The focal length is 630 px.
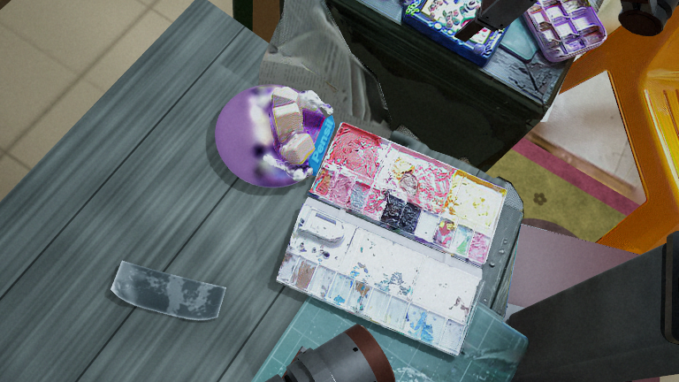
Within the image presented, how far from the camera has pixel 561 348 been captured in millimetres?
1095

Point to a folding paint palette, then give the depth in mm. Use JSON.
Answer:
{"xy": [438, 205], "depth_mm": 991}

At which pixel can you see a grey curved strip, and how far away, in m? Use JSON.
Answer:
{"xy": [133, 290], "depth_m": 0.880}

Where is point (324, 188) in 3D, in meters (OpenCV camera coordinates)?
(-0.023, -0.003, 0.977)

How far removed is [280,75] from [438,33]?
15.58 inches

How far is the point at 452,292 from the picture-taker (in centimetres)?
93.8

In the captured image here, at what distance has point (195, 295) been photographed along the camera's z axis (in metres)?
0.894

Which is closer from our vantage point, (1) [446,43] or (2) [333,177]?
(2) [333,177]

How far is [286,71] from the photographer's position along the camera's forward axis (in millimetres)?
1049

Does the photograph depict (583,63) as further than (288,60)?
Yes

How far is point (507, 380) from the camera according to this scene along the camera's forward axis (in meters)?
0.911

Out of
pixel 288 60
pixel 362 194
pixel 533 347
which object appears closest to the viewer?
pixel 362 194

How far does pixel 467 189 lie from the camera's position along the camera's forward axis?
3.308 feet

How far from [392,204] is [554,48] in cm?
58.5

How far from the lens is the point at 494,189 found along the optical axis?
101.5 centimetres

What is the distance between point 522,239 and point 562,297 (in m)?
0.338

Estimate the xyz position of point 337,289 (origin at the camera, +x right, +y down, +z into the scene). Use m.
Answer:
(-0.003, 0.144, 0.916)

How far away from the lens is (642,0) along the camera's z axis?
991 mm

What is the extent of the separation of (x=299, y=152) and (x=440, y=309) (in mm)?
316
